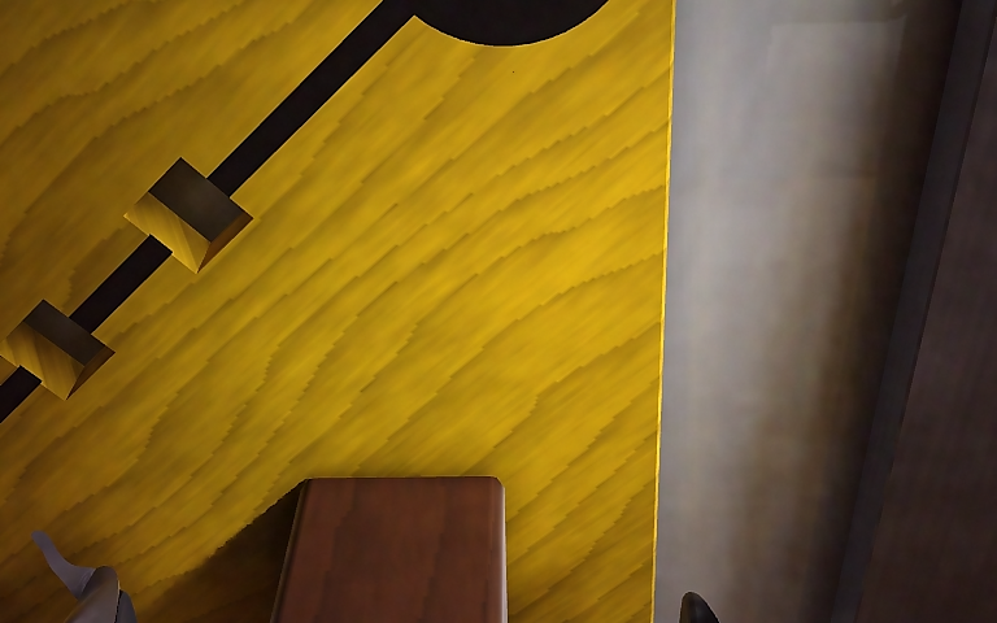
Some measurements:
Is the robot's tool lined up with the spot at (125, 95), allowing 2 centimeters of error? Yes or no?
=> No.
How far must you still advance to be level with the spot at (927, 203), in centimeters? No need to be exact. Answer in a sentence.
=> The spot at (927, 203) lies ahead of the gripper tips, along the gripper axis, by 3 centimeters.
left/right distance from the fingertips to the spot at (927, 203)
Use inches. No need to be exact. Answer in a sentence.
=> To be in line with the spot at (927, 203), the fingertips should slide 2 inches right.
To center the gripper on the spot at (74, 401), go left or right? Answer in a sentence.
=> The lateral correction needed for the spot at (74, 401) is to the left.
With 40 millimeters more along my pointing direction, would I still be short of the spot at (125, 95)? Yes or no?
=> No.
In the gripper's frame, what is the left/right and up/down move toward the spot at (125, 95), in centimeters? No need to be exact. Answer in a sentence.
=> To center the spot at (125, 95) on the tool axis, the gripper moves 2 centimeters left and 5 centimeters up.
